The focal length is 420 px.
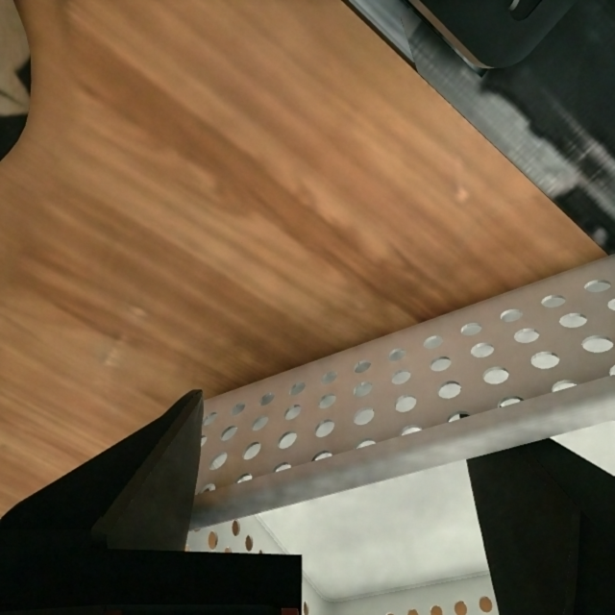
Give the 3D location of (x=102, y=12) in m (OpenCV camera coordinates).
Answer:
(-0.067, -0.096, 0.139)

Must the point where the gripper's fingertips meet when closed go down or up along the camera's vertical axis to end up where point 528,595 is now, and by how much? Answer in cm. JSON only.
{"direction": "down", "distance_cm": 2.8}

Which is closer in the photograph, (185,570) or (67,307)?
(185,570)

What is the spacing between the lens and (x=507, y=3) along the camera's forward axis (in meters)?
0.11

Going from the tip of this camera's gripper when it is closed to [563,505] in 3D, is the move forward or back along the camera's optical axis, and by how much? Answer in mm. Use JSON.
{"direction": "back", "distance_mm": 60}

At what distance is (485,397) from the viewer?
128 millimetres

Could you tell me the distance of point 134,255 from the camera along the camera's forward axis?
0.18 meters

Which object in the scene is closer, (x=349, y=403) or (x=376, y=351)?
(x=349, y=403)

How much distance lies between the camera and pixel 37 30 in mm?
142

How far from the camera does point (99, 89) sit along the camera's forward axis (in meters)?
0.15

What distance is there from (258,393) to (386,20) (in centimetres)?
15.2

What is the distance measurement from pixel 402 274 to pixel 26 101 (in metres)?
0.15

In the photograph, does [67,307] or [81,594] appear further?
[67,307]

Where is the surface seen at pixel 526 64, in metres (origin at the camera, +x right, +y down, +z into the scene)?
(0.072, -0.079, 0.139)

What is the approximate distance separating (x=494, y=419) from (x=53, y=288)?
186 millimetres

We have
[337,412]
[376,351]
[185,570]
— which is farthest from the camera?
[376,351]

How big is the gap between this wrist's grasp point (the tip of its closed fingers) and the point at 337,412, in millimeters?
6

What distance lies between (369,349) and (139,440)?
0.336ft

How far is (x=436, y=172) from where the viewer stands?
0.16m

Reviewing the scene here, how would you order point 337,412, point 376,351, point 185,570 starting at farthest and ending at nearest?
point 376,351, point 337,412, point 185,570

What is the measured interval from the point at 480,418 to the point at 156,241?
139 millimetres

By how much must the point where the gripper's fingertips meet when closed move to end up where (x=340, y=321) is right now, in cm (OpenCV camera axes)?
(0.7, -3.6, 3.8)

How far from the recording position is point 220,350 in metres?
0.20

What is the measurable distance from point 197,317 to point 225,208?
0.05 meters

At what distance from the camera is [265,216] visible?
0.17 m

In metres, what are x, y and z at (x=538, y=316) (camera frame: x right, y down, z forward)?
(0.082, 0.003, 0.150)

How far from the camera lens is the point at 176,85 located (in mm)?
147
